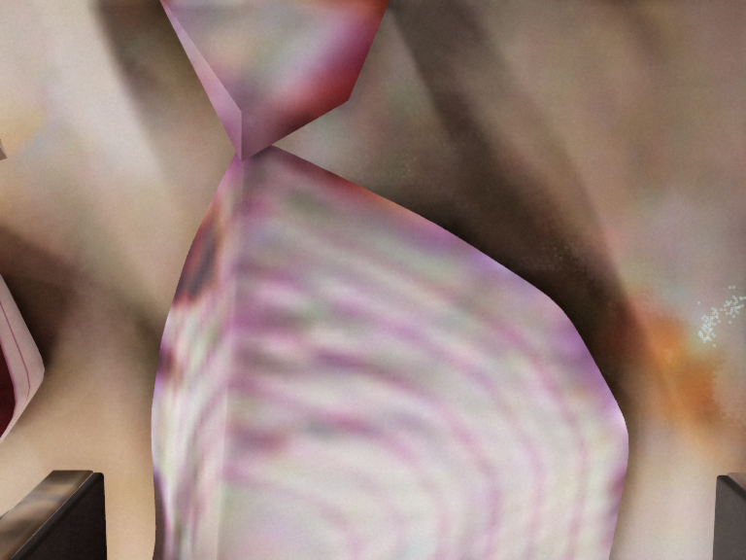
- jaw tip to pixel (499, 186) distance: 47 millimetres
- sideways move to pixel (447, 213): right by 5 millimetres
- Euclidean distance to pixel (26, 63) from fingertips: 80 millimetres
- Image-frame vertical shift to point the gripper at pixel (447, 213): up
- remaining gripper advance to pixel (447, 213): 6 millimetres
